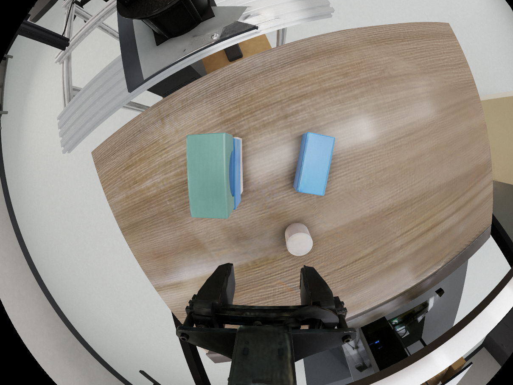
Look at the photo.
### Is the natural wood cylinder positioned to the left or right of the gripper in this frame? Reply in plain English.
Relative to my fingers, the natural wood cylinder is on my right.

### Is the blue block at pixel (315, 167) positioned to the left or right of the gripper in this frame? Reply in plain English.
Relative to my fingers, the blue block at pixel (315, 167) is on my right.

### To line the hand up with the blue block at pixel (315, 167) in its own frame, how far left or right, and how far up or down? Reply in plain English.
Aligning the claw with the blue block at pixel (315, 167) in the tool frame takes 46 mm to the right and 81 mm up.

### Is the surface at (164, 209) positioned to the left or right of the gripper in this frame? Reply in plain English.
Relative to my fingers, the surface at (164, 209) is on my left.

